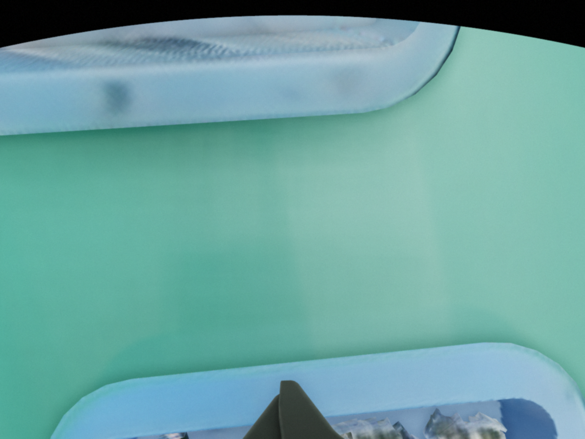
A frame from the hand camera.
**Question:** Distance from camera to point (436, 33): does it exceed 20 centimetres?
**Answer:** no

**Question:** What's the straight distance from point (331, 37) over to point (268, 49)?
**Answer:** about 1.5 centimetres

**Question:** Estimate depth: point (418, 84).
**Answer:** about 13.5 centimetres

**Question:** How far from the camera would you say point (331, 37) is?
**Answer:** about 14.3 centimetres

